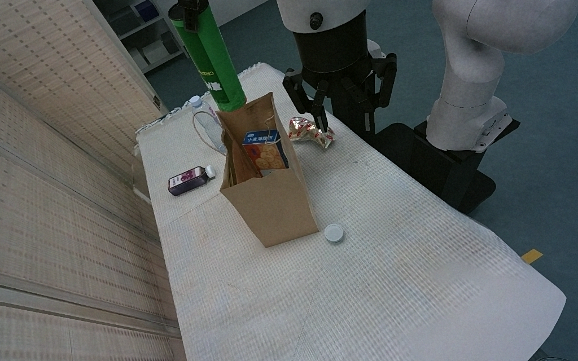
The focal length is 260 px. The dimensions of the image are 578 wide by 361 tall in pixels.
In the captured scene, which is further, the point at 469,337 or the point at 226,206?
the point at 226,206

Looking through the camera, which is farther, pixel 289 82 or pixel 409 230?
pixel 409 230

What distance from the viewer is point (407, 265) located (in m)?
0.58

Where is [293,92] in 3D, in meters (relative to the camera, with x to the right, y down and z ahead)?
(0.006, -0.116, 0.339)

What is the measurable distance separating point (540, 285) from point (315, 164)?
582 millimetres

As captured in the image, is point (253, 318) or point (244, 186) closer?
point (244, 186)

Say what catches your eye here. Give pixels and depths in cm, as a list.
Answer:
- green can (217, 72): 48.5 cm
- brown paper bag (275, 203): 56.0 cm
- dark purple bottle (180, 185): 87.9 cm

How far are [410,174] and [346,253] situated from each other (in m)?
0.47

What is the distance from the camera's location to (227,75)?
50.0cm

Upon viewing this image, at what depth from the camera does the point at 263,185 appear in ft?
1.66

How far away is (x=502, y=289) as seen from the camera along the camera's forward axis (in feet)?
1.69

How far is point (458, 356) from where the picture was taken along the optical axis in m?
0.47

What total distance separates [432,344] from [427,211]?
290mm

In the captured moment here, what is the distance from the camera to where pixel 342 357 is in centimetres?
51.8

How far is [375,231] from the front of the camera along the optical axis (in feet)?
2.13

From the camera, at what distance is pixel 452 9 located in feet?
1.67

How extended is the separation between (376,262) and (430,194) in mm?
233

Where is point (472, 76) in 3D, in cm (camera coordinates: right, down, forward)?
(39.5, -22.4, 55.4)
